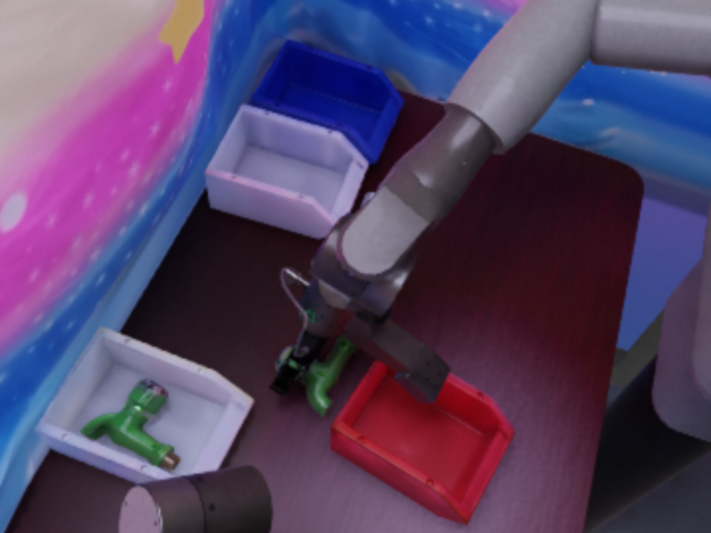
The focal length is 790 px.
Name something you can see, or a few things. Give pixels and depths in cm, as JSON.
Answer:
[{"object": "red bin", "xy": [408, 458], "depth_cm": 93.6}, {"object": "blue bin", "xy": [300, 72], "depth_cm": 117.2}, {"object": "green faucet", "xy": [159, 454], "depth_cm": 90.5}, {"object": "white bin", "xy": [280, 155], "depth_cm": 113.2}]

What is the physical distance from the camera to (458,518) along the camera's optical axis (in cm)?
87.0

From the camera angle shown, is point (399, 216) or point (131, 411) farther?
point (131, 411)

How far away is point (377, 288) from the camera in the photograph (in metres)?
0.705

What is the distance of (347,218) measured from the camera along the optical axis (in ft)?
2.350

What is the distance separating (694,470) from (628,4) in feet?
3.342

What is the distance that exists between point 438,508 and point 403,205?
377 millimetres

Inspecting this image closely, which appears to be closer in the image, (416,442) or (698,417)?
(698,417)

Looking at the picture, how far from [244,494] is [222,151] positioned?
22.40 inches

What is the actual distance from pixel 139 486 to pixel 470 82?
438mm

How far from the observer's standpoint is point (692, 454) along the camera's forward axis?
3.011 feet

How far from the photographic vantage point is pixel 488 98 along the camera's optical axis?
71.8 cm

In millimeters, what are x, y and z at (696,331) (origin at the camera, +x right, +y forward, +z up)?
(306, 675, -60)

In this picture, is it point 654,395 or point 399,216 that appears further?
point 654,395

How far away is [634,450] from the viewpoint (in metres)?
0.983

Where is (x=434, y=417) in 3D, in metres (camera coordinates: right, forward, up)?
(0.097, 0.961, -0.181)

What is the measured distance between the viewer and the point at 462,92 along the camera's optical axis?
73.4 cm

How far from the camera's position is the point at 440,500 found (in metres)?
0.857
